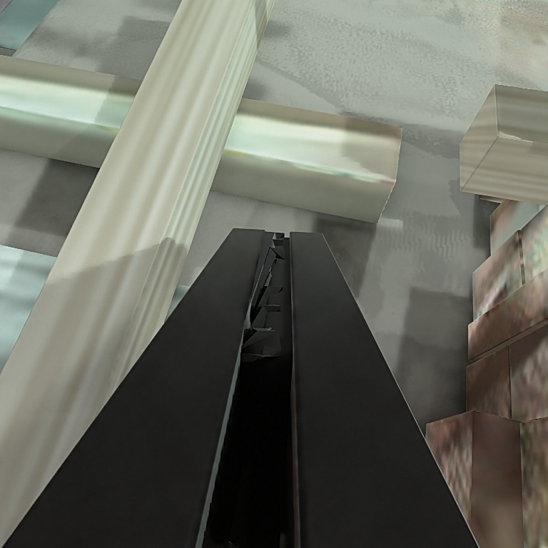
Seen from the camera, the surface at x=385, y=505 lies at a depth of 2 centimeters.
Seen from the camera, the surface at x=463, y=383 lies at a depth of 12 centimeters.
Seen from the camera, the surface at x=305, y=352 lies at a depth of 3 centimeters.
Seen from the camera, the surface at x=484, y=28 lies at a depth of 20 centimeters.
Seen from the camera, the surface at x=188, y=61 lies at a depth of 12 centimeters.
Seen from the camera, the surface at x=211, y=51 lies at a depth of 12 centimeters.
